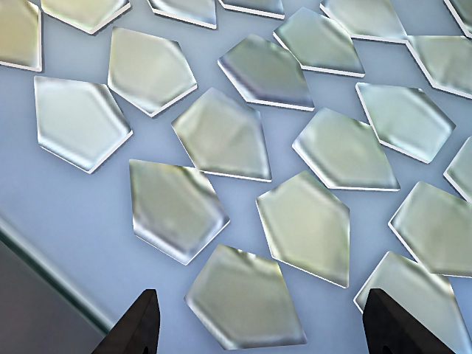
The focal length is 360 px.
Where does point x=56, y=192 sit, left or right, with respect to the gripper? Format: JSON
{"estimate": "left"}
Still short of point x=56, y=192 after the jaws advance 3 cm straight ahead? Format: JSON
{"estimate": true}
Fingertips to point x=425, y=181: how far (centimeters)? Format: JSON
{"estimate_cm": 12.6}
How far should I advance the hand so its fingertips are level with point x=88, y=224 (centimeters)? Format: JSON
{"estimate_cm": 6.4}
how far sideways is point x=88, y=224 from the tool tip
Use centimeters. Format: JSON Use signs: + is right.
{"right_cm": -8.0}
